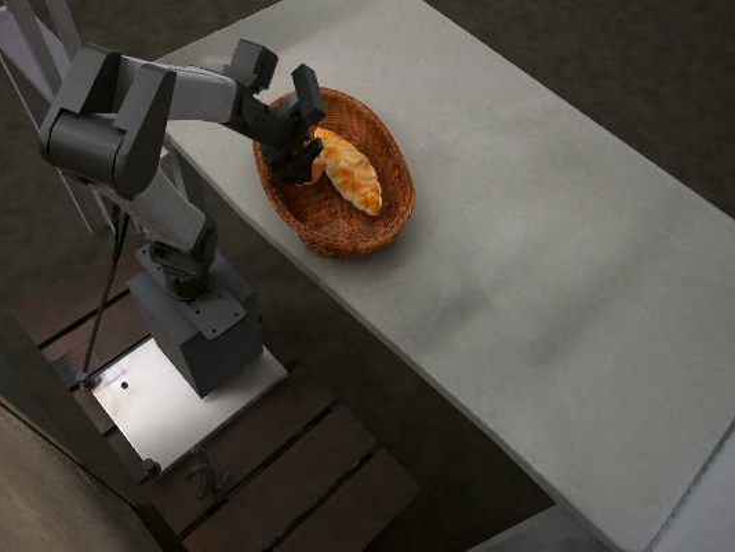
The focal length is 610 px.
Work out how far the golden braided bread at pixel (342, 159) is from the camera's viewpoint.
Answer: ~1.043 m
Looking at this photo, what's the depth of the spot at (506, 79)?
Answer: ~1.252 m
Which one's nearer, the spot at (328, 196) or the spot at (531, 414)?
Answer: The spot at (531, 414)
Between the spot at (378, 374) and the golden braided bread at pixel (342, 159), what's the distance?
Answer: ~0.853 m
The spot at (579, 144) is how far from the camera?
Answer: ~1.177 m
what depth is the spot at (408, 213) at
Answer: ~0.980 m
